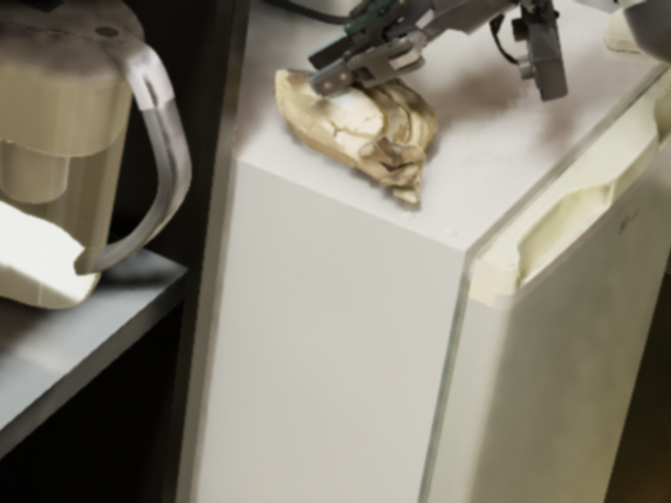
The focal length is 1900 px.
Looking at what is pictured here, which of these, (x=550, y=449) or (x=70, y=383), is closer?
(x=70, y=383)

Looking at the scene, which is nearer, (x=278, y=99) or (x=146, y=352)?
(x=278, y=99)

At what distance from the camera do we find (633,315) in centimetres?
182.9

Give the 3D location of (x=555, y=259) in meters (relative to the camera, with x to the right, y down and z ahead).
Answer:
(0.174, 0.006, 1.499)

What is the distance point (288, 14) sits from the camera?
5.712 feet

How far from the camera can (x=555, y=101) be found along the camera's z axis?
1.67 meters

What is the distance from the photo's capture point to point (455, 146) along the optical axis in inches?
62.04

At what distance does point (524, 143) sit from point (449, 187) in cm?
11.2

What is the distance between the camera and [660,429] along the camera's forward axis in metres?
2.68

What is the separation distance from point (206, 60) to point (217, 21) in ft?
0.20

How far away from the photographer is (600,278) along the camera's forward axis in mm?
1639

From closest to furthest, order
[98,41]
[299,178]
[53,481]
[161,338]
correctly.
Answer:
[98,41] < [299,178] < [161,338] < [53,481]

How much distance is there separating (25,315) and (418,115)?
13.78 inches

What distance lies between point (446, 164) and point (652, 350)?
1.37 meters

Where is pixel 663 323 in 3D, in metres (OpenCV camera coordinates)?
(0.501, 0.110, 2.908)

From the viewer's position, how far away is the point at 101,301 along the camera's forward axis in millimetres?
1513

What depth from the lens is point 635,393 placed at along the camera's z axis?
2.75 m

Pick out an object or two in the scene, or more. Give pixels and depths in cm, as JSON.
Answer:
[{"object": "crumpled bag", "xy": [382, 140], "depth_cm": 144.0}]
